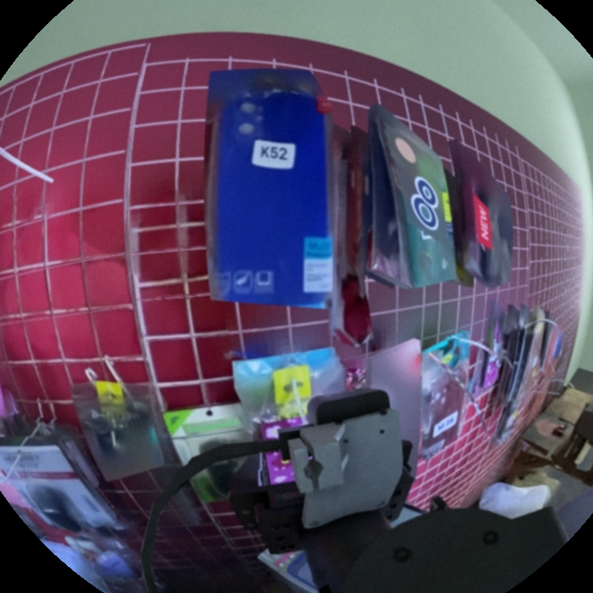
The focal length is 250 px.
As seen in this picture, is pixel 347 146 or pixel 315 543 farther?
pixel 347 146

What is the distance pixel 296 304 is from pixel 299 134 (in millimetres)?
129

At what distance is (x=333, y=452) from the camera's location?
0.083 meters

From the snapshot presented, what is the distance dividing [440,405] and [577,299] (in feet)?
4.054

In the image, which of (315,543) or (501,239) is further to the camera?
(501,239)

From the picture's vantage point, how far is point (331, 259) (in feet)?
0.610

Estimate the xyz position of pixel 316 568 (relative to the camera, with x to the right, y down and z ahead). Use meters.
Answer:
(0.009, 0.149, 0.080)

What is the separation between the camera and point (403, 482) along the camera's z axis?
0.121 metres

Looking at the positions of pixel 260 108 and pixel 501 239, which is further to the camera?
pixel 501 239

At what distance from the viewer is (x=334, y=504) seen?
0.099 m

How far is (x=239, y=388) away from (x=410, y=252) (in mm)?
193

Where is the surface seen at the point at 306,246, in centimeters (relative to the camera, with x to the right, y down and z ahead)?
(0.7, -3.6, 18.0)

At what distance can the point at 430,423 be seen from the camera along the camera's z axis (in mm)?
269

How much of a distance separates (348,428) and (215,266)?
13.1 cm

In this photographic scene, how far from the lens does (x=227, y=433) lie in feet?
0.858

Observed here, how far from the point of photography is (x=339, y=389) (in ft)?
0.791

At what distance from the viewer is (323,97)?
0.159 metres
